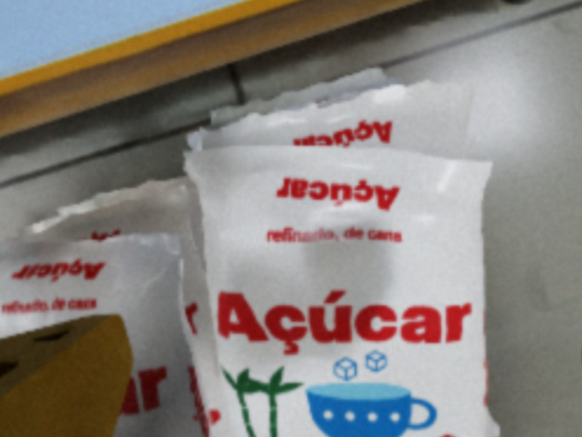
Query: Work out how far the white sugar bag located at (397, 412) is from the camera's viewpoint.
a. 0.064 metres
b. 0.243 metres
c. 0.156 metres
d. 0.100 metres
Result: b.
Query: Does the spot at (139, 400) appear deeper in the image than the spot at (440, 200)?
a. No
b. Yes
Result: b.
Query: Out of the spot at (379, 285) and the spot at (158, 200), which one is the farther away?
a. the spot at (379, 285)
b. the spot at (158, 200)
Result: b.
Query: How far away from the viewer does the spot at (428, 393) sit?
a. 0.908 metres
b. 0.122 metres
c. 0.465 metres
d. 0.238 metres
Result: d.
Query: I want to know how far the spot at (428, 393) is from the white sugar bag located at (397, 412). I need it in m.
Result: 0.019 metres
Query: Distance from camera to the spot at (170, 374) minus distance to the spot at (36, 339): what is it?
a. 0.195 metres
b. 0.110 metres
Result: a.
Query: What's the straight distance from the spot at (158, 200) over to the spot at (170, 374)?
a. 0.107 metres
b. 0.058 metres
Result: a.
